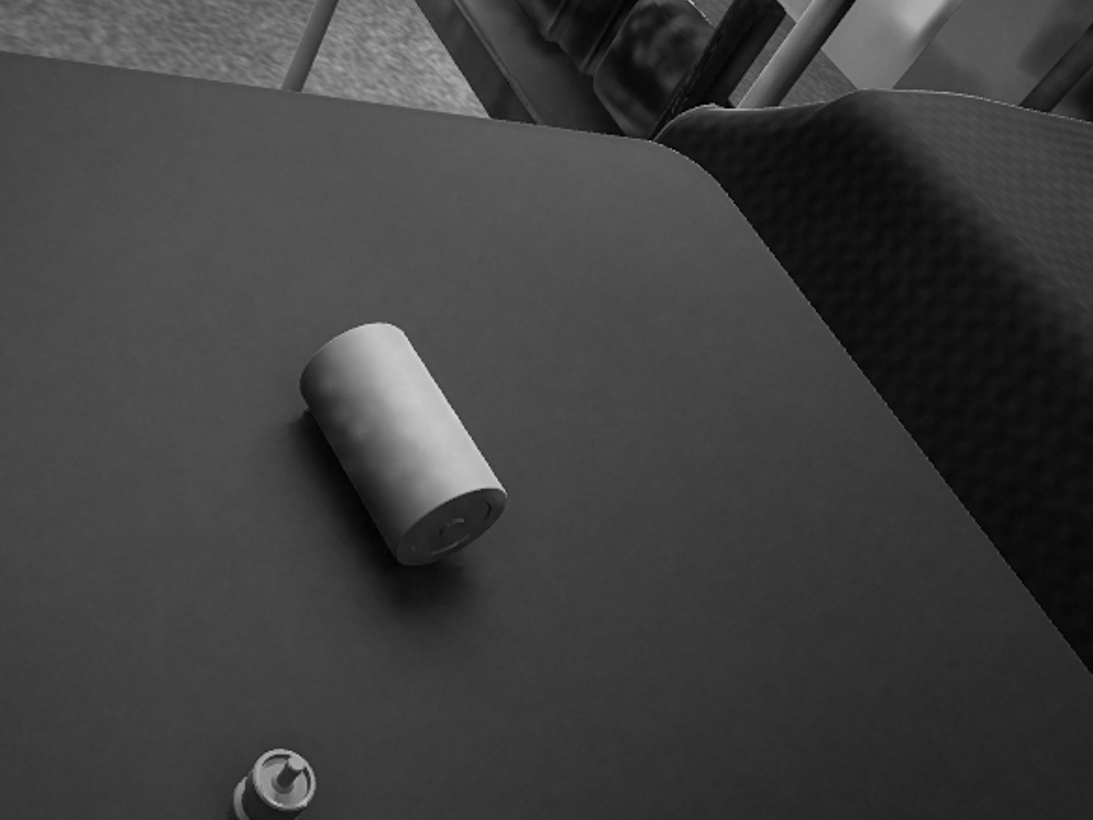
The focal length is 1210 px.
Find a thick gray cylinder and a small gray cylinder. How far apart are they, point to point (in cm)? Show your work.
Thick gray cylinder: pixel (384, 453), depth ≈ 30.4 cm
Small gray cylinder: pixel (283, 798), depth ≈ 24.4 cm
Gap in the image plane ≈ 7.2 cm
Depth gap = 30.4 − 24.4 = 6.0 cm
Total distance = √(gap in the image plane² + depth gap²) = √(7.2² + 6.0²) = 9.4 cm
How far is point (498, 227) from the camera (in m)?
0.444
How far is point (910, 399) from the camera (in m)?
0.686
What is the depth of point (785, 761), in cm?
32.8
